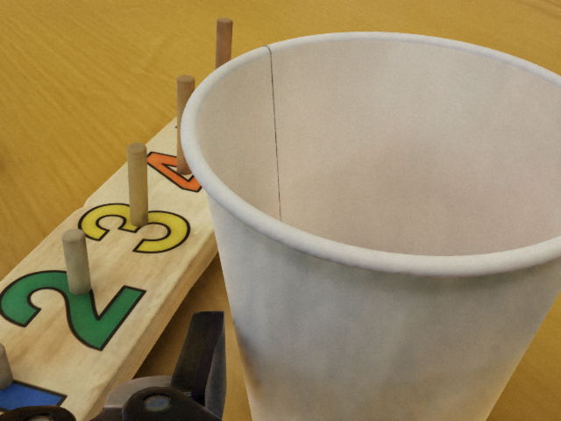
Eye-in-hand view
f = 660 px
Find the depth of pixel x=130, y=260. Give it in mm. approx. 222mm
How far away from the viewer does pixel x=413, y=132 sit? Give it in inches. approx. 6.9in
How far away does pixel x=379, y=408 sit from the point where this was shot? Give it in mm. approx. 129mm
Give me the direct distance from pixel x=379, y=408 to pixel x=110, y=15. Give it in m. approx. 0.406m
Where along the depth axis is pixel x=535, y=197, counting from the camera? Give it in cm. approx. 15.7cm
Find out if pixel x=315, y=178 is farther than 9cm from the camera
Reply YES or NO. YES
